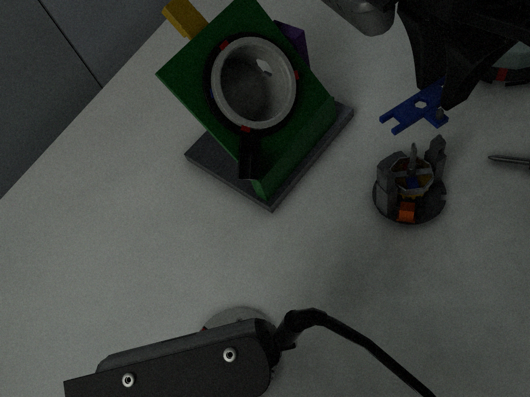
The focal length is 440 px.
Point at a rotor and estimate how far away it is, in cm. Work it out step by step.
Location: (407, 180)
Opposite edges: (397, 159), (428, 189)
Apparent span = sqrt((428 - 397)**2 + (189 - 159)**2) = 43 px
Real span ~ 3.7 cm
Depth = focal length * real span / apparent span = 440 * 3.7 / 43 = 37.9 cm
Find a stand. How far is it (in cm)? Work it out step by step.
Location: (312, 109)
Opposite edges: (185, 45), (319, 157)
Apparent span = sqrt((319 - 185)**2 + (157 - 45)**2) = 175 px
Real span ~ 16.6 cm
Depth = focal length * real span / apparent span = 440 * 16.6 / 175 = 41.7 cm
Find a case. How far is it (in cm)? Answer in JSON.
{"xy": [260, 94], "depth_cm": 43.3}
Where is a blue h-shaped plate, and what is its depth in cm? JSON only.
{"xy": [428, 94], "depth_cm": 32.1}
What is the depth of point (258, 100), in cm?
43.3
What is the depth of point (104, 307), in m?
0.415
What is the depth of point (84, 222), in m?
0.473
